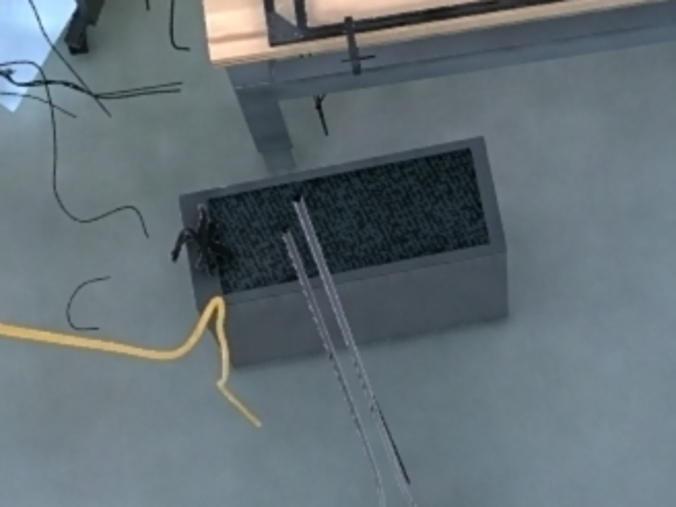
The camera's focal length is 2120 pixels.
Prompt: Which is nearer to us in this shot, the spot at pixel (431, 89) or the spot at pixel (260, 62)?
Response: The spot at pixel (260, 62).

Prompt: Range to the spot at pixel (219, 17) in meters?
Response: 3.86 meters.

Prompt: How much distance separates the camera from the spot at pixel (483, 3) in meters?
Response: 3.81 meters.

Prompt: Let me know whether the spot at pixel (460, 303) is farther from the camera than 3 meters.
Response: Yes.

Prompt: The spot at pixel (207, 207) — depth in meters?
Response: 4.09 meters.

